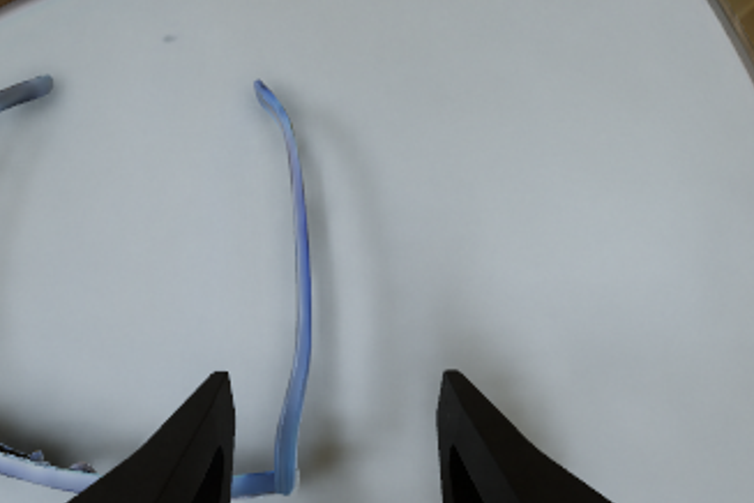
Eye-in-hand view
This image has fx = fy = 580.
The picture puts pixel (365, 464) at a depth of 7 inches.
